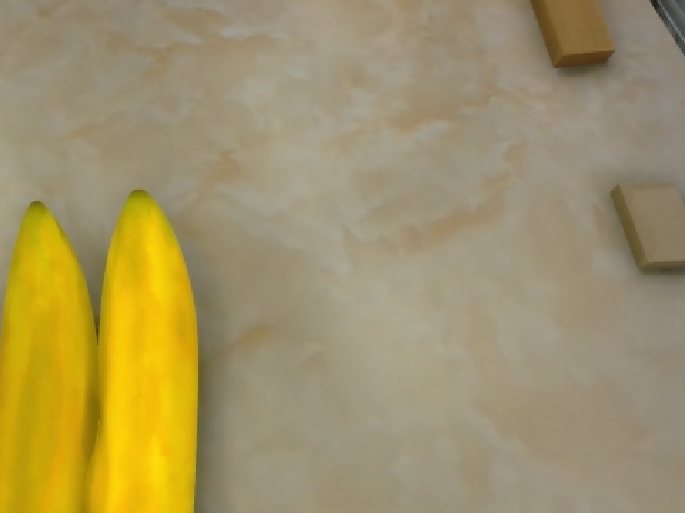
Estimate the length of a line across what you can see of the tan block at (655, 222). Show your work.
Physical size ≈ 3.8 cm
Opposite edges: (641, 182), (672, 267)
Size in pixels = sqrt((672 - 641)^2 + (267 - 182)^2) = 90 px
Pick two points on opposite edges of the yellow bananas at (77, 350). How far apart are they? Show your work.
Physical size ≈ 6.8 cm
Opposite edges: (0, 350), (198, 350)
Size in pixels = 198 - 0 = 198 px
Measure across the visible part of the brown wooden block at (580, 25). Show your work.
Physical size ≈ 2.8 cm
Opposite edges: (543, 39), (603, 18)
Size in pixels = sqrt((603 - 543)^2 + (39 - 18)^2) = 64 px
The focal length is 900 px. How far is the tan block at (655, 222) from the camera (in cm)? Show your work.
Distance = focal length * physical size / size in pixels = 900 * 3.8 / 90 = 38.0 cm
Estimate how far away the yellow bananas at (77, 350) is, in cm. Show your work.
Distance = focal length * physical size / size in pixels = 900 * 6.8 / 198 = 30.9 cm
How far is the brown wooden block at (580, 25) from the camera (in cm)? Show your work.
Distance = focal length * physical size / size in pixels = 900 * 2.8 / 64 = 39.4 cm
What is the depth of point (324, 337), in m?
0.356
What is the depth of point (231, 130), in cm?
38.4
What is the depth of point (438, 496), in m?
0.339
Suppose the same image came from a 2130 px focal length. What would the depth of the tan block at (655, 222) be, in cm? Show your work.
Distance = focal length * physical size / size in pixels = 2130 * 3.8 / 90 = 89.9 cm
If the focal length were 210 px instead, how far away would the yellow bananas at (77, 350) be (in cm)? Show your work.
Distance = focal length * physical size / size in pixels = 210 * 6.8 / 198 = 7.2 cm
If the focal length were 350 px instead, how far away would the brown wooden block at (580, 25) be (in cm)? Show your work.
Distance = focal length * physical size / size in pixels = 350 * 2.8 / 64 = 15.3 cm
